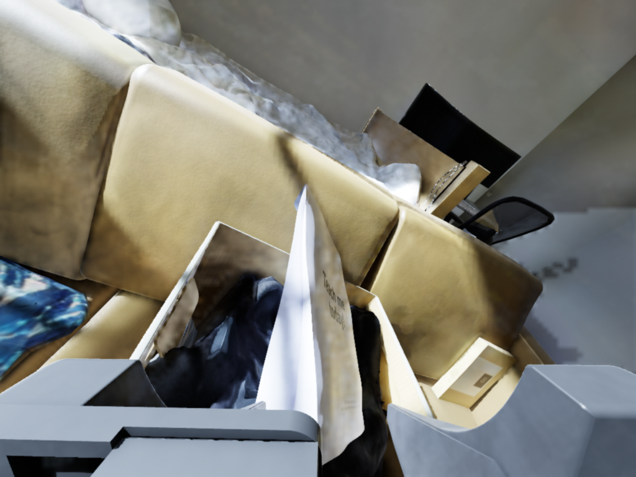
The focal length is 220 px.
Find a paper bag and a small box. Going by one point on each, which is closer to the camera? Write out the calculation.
Paper bag: pixel (314, 301), depth ≈ 23.0 cm
Small box: pixel (469, 372), depth ≈ 65.2 cm
Depths: 23.0 < 65.2
Closer: paper bag
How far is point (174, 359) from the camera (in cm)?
21.9
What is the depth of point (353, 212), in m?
0.480
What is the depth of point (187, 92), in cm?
37.8
